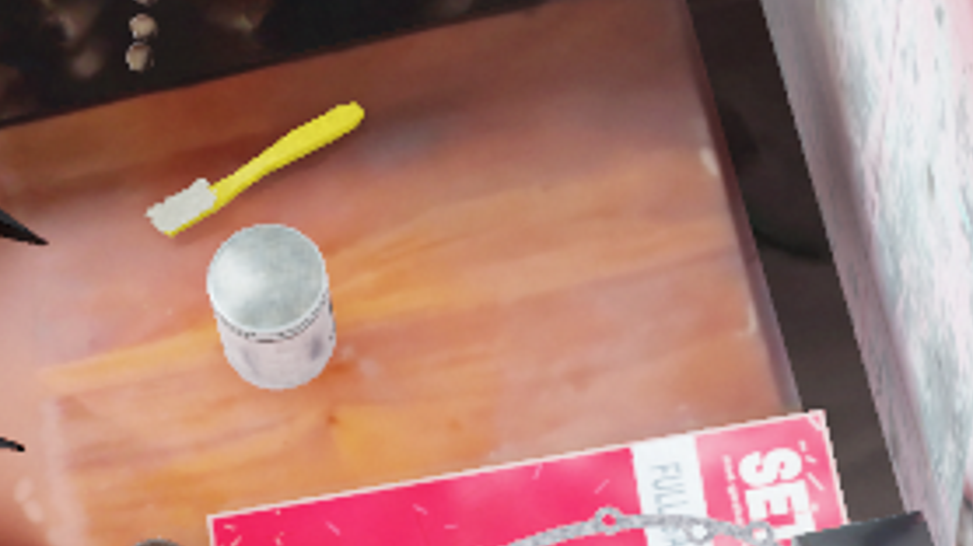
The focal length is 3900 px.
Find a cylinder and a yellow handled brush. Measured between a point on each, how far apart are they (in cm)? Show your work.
Cylinder: pixel (288, 288), depth ≈ 183.8 cm
Yellow handled brush: pixel (201, 197), depth ≈ 192.9 cm
Offset in the image plane ≈ 6.0 cm
Depth offset = 192.9 - 183.8 = 9.1 cm
Total distance = √(offset in the image plane² + depth offset²) = √(6.0² + 9.1²) = 10.9 cm
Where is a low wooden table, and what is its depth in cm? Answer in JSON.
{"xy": [484, 166], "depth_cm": 193.4}
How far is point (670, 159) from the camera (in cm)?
192.4
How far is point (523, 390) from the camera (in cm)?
188.0
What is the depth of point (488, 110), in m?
1.95
